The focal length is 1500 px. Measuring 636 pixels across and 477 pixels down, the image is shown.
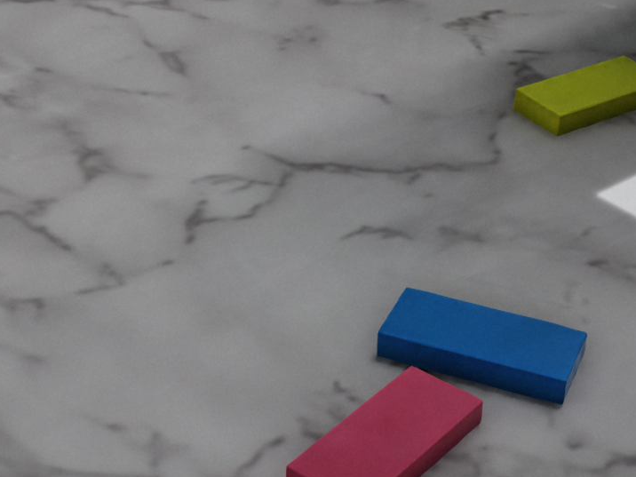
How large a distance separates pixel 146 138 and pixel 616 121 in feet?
0.444

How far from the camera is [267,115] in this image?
43.1cm

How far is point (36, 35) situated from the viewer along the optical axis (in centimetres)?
47.0

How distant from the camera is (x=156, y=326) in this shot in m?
0.344

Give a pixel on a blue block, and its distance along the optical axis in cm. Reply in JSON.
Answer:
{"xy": [480, 337], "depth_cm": 33.3}

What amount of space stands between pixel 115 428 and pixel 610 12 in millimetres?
258

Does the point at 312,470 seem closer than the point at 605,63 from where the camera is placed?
Yes

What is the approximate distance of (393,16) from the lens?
49.1 centimetres

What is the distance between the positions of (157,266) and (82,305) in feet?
0.076

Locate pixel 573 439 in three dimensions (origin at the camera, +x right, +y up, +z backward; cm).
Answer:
(5.4, -4.2, -31.5)

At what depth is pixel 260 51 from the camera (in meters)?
0.466

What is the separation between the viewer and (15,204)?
38.6 centimetres

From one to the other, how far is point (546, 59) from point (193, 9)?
0.116 metres

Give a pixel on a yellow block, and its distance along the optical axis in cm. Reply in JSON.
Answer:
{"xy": [596, 90], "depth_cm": 43.5}

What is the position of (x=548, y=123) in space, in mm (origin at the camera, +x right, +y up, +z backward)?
(65, 33, -427)

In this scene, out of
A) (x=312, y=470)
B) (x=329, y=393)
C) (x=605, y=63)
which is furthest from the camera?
(x=605, y=63)

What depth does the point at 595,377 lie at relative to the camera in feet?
1.092

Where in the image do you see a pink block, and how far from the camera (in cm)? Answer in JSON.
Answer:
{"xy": [374, 444], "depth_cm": 30.2}

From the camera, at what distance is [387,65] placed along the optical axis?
1.511ft

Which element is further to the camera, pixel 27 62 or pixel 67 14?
pixel 67 14
